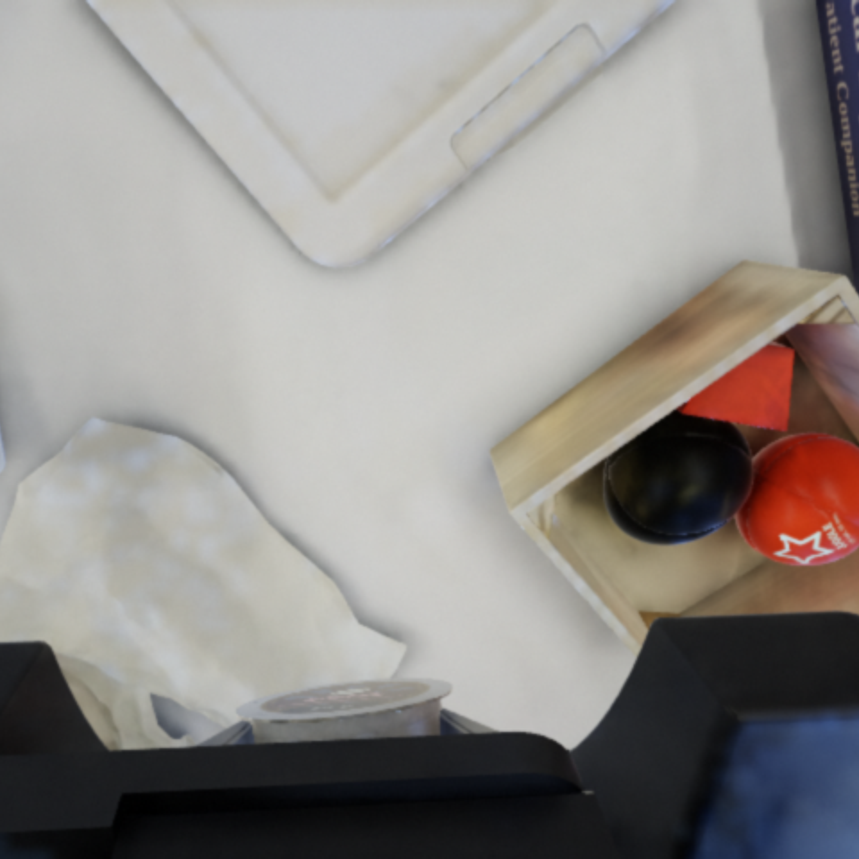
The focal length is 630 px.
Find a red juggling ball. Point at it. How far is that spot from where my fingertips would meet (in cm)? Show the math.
Where the fingertips would meet: at (342, 728), depth ≈ 15.3 cm
Red juggling ball: at (804, 503), depth ≈ 23.7 cm
Forward = object depth − fingertip depth = 23.7 − 15.3 = 8.4 cm
Right of the fingertips ≈ 17.1 cm
Down from the fingertips ≈ -4.5 cm
Total distance = √(forward² + right² + down²) = √(8.4² + 17.1² + (-4.5)²) = 19.6 cm
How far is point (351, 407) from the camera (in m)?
0.289
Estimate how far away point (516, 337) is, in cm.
27.3
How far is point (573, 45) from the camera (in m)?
0.226
